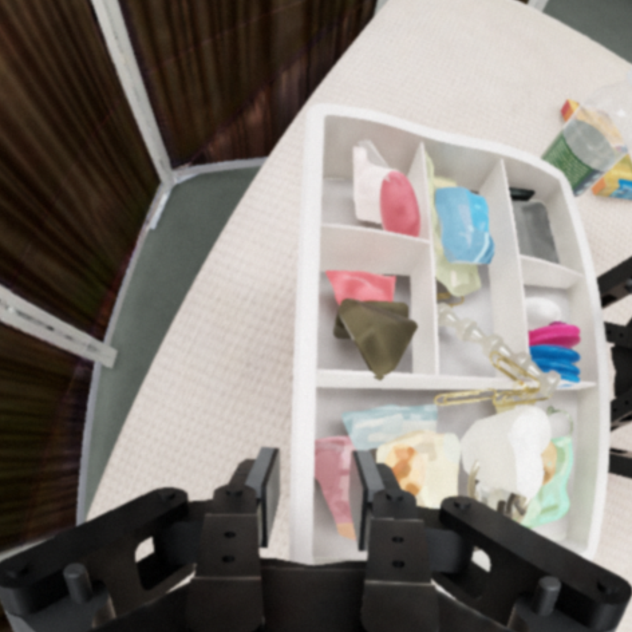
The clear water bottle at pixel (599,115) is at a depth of 0.272 m.
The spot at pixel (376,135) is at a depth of 0.187 m.
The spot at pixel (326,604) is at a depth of 0.063 m.
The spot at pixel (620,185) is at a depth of 0.421 m.
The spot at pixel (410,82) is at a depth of 0.488 m.
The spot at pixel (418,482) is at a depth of 0.153 m.
